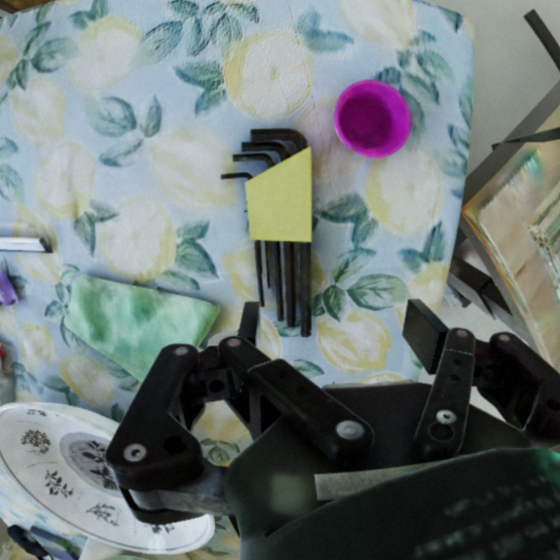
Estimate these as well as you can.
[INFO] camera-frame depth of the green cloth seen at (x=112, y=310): 29.1 cm
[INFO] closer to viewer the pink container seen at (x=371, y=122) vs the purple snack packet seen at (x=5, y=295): the pink container
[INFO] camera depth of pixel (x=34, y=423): 34.2 cm
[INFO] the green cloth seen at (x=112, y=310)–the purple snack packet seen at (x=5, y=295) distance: 15.0 cm
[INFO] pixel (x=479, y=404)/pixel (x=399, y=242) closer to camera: pixel (x=399, y=242)
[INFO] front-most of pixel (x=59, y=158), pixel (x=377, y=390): pixel (x=377, y=390)
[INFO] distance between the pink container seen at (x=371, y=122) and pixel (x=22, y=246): 35.7 cm
